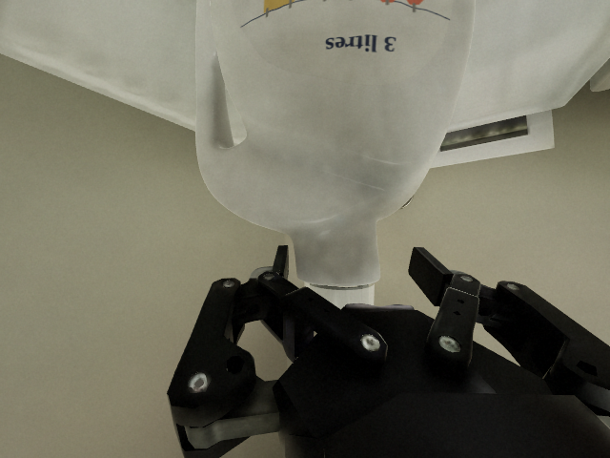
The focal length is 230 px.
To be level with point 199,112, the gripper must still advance 3.7 cm.
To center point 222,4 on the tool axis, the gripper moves 7.8 cm left and 15.2 cm up.
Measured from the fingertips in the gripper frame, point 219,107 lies 9.5 cm left, 10.2 cm up and 4.2 cm forward.
